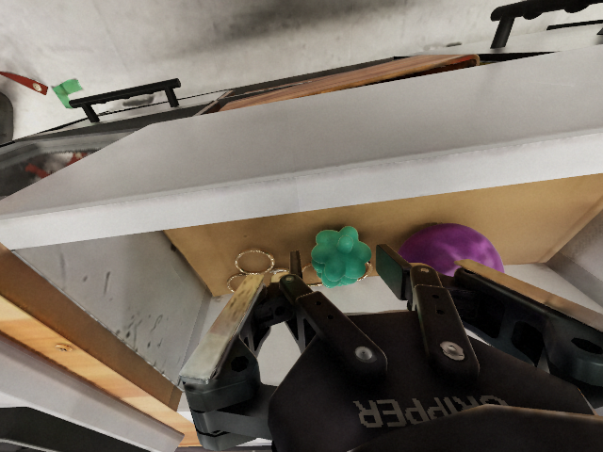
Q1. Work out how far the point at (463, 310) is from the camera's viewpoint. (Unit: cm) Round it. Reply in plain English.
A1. Looks like 12 cm.

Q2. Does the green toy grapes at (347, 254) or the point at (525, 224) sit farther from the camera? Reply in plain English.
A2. The point at (525, 224) is the more distant one.

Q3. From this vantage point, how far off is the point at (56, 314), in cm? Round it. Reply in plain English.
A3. The depth is 8 cm.

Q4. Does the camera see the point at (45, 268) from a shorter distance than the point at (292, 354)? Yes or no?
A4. Yes

